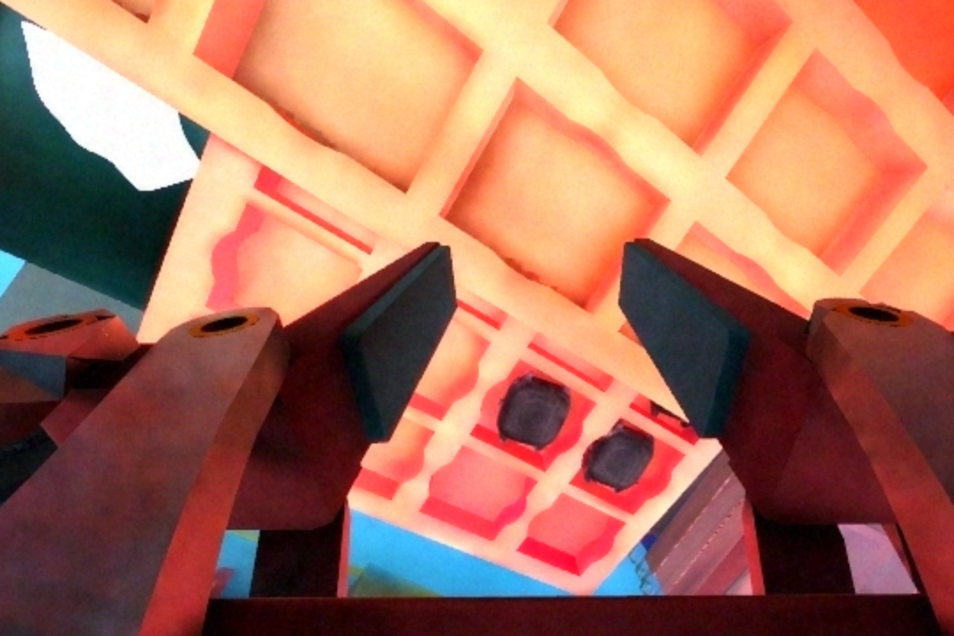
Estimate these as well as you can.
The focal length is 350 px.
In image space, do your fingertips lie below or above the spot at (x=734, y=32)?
The fingertips appear below the spot at (x=734, y=32) in the picture.
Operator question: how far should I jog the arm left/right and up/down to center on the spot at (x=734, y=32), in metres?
Needs 0.087 metres right and 0.081 metres up to point at the spot at (x=734, y=32).
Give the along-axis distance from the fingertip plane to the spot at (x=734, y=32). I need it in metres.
Close to 0.092 metres.
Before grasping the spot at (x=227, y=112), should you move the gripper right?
no
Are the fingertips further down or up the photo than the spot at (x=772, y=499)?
The fingertips are further up in the photo.
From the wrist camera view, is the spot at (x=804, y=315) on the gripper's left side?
no
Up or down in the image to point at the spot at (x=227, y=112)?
Looks like up.
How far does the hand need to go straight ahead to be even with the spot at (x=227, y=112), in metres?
The spot at (x=227, y=112) is 0.044 metres ahead.
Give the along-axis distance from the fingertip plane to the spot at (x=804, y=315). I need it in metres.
0.057 metres.
